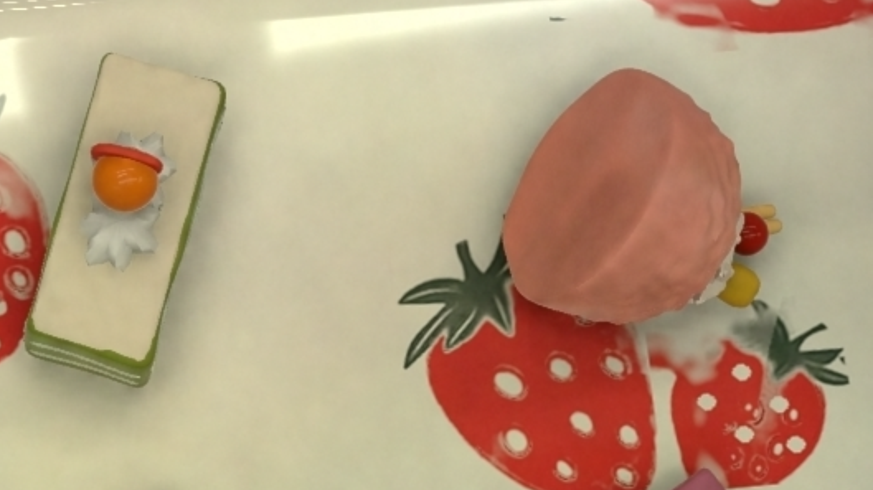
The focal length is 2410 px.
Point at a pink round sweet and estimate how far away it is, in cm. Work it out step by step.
Position in the image: (667, 236)
Endpoints: (526, 163), (762, 250)
Apparent size = √((762 - 526)² + (250 - 163)²) = 252 px
Actual size ≈ 5.5 cm
Distance = focal length × actual size / apparent size = 2410 × 5.5 / 252 = 52.6 cm
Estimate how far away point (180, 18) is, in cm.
55.8
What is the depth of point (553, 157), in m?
0.54
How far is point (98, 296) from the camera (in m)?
0.51
